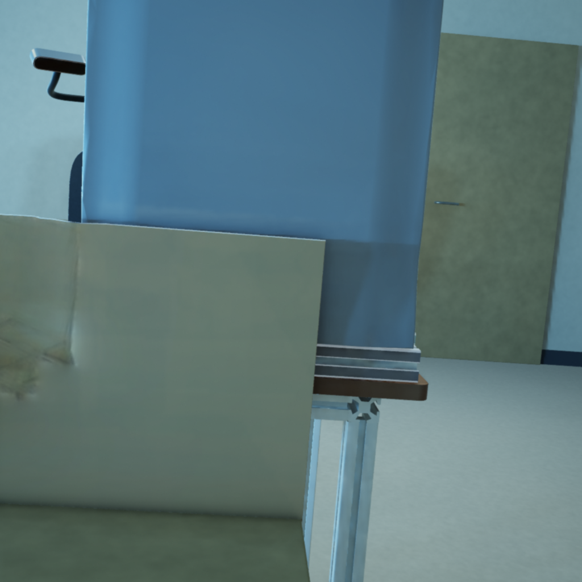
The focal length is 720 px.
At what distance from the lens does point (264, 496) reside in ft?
2.59

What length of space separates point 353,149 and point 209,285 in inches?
8.56

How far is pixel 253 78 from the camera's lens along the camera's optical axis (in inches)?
30.52

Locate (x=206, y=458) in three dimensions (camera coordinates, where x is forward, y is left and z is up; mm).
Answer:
(782, 92, -183)

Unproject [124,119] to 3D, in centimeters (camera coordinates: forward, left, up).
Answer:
(77.4, 17.9, 18.5)

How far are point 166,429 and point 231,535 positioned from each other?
130mm

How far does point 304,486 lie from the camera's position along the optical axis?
0.79 meters

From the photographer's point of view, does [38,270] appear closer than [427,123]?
Yes

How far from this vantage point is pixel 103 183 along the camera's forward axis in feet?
2.57

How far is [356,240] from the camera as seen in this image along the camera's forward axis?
2.630ft

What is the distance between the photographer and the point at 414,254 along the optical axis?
81.7cm

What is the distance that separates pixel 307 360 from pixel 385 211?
0.19 metres

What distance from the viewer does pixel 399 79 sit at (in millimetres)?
786

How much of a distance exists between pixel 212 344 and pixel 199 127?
23.4 centimetres

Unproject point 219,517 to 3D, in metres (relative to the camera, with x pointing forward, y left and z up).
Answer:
(0.782, 0.078, -0.247)

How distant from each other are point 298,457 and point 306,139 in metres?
0.35

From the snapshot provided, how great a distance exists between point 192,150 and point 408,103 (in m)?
0.24

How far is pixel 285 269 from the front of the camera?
76.1 centimetres

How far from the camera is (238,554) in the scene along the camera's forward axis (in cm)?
70.4
